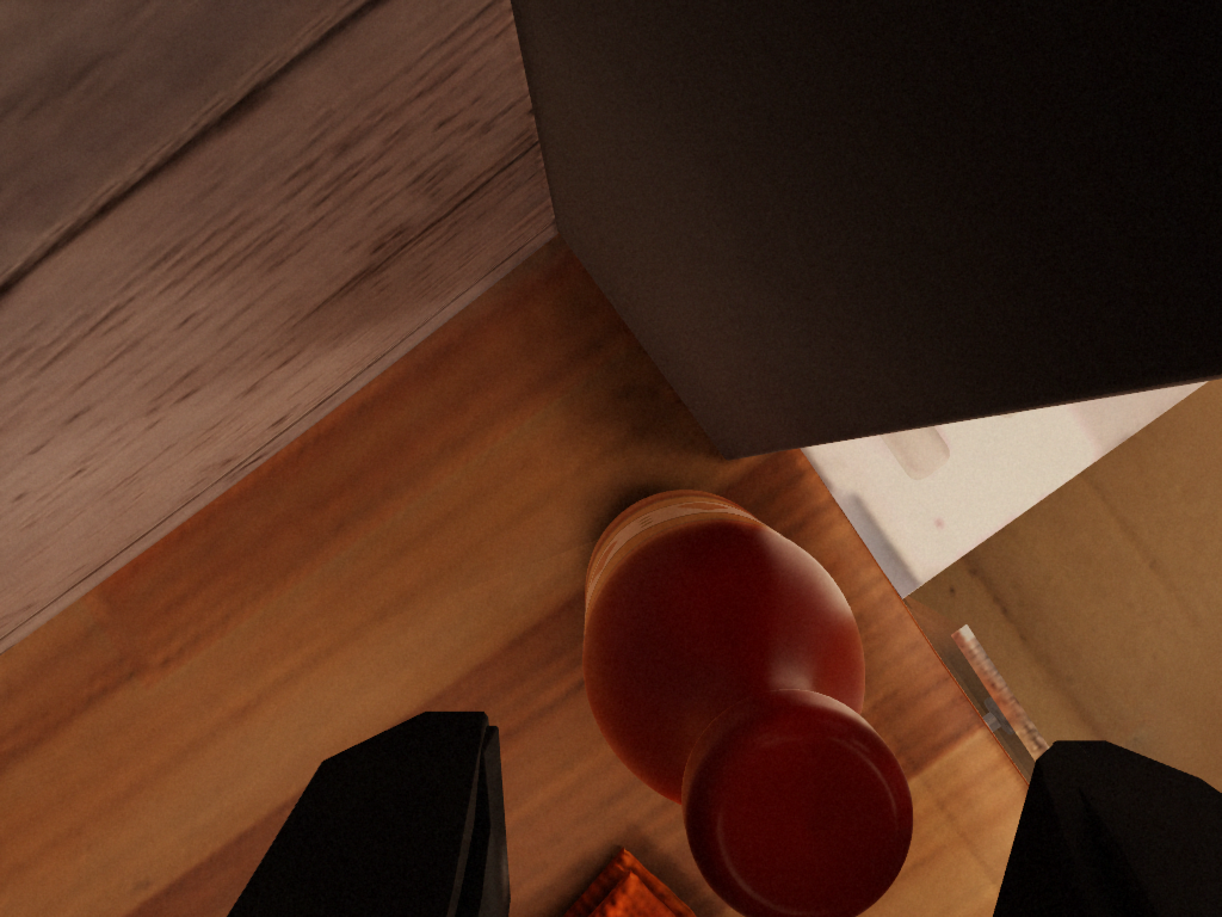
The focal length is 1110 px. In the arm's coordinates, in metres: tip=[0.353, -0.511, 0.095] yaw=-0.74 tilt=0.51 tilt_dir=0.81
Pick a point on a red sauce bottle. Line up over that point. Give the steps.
Red sauce bottle: pixel (726, 644)
Spot straight below the gripper: (669, 611)
Offset right in the image ≈ 0.000 m
Offset up in the image ≈ 0.011 m (measured parallel to the ground, though from here the point appears below the landing spot)
Image right, in the arm's axes = (cos(yaw), sin(yaw)) = (cos(-0.74), sin(-0.74)) = (0.738, -0.674)
Image up, in the arm's axes = (-sin(yaw), cos(yaw)) = (0.674, 0.738)
Move = offset right × image right + offset up × image up = 0.000 × (0.738, -0.674) + 0.011 × (0.674, 0.738) = (0.007, 0.008) m
Goal = tip + move = (0.353, -0.511) + (0.007, 0.008) = (0.360, -0.503) m
Length of the move = √(0.007² + 0.008²) = 0.011 m
Lined up before the move (within 0.02 m)? 0.011 < 0.02, so yes
